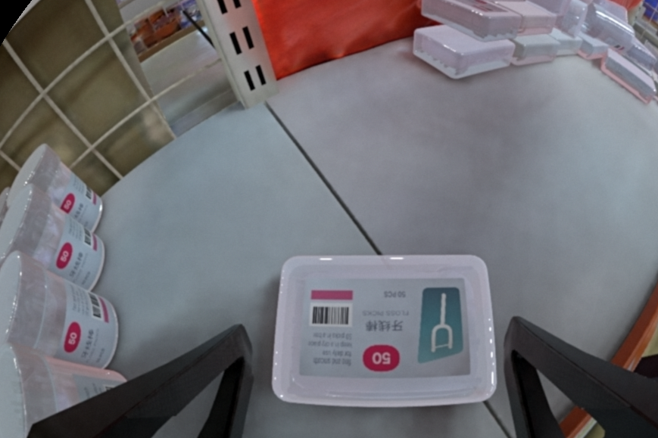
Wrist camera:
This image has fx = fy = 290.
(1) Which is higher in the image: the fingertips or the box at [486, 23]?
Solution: the box at [486, 23]
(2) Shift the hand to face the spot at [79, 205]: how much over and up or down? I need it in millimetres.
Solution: left: 214 mm, up: 40 mm
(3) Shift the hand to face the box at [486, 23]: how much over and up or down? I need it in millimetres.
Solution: right: 90 mm, up: 157 mm
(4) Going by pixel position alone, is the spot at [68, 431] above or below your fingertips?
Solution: below
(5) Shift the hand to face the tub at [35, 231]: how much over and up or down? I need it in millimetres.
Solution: left: 185 mm, up: 44 mm
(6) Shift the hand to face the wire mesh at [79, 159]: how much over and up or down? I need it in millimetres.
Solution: left: 230 mm, up: 72 mm
